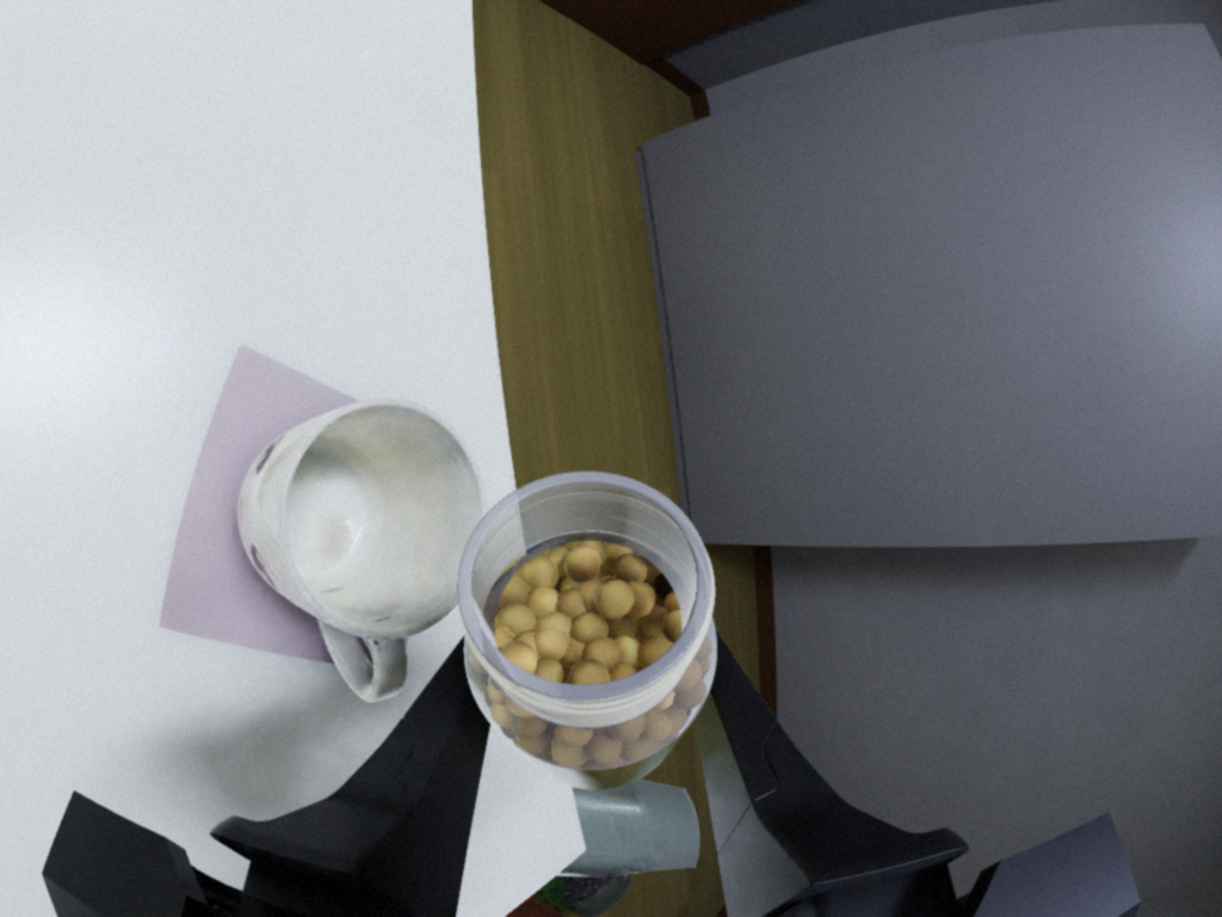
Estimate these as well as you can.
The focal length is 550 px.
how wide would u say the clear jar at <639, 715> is About 3.3 centimeters.
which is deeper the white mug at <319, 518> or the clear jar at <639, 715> The white mug.
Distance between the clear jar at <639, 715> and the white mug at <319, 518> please About 18.6 centimeters.
